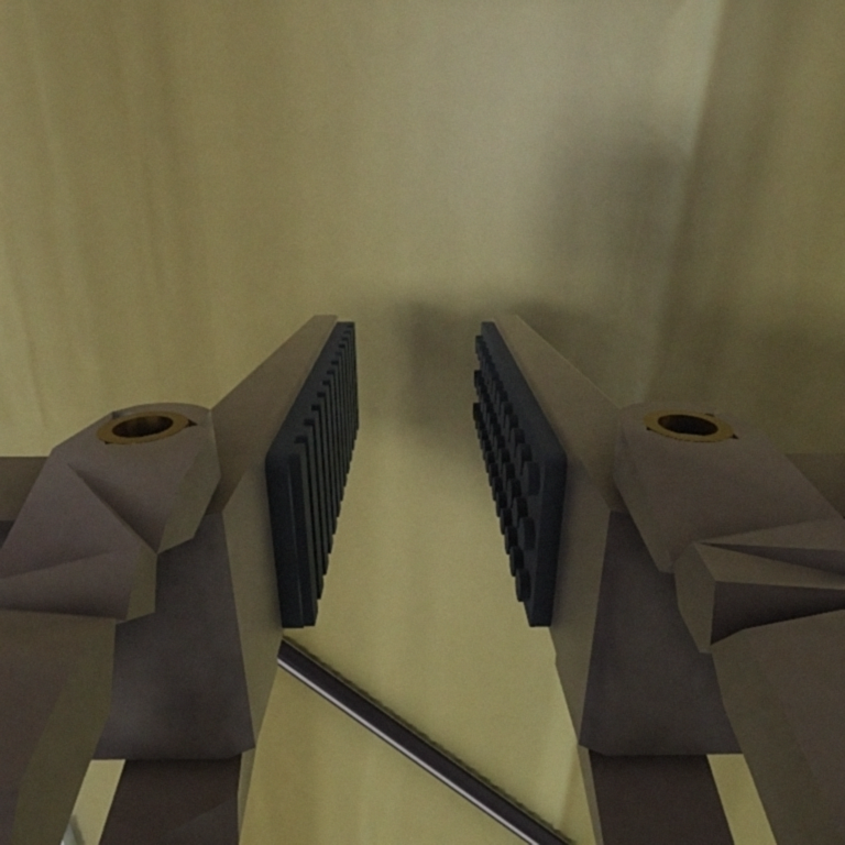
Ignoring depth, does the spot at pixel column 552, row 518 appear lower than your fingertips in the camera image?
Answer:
yes
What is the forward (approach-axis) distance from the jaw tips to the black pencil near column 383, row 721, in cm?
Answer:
4.1 centimetres
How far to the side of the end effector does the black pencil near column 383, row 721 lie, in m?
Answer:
0.010 metres to the left
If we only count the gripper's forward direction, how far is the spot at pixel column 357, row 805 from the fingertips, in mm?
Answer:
48 millimetres
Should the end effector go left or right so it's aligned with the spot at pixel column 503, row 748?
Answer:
right
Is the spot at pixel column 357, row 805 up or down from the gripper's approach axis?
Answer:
down
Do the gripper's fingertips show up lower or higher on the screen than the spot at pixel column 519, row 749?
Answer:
higher
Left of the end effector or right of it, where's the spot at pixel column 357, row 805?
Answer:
left
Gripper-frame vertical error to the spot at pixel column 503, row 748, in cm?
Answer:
13.3 centimetres down
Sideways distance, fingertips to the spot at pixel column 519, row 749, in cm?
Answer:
3.2 centimetres to the right
